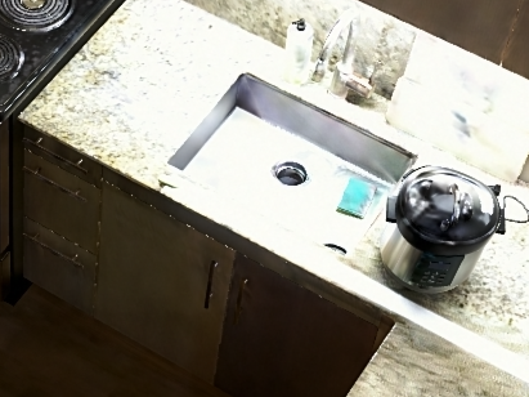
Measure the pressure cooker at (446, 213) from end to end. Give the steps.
Real size ≈ 30.6 cm
Opposite edges: (394, 278), (476, 177)
Apparent size = √((476 - 394)² + (278 - 177)²) = 130 px
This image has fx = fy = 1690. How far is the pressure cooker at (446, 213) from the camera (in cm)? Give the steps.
Distance from the camera = focal length × real size / apparent size = 1690 × 30.6 / 130 = 397.8 cm
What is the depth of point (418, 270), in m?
3.94
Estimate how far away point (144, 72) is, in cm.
447.1
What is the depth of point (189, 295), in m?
4.50
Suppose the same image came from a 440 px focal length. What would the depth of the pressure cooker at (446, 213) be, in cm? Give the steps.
Distance from the camera = focal length × real size / apparent size = 440 × 30.6 / 130 = 103.6 cm
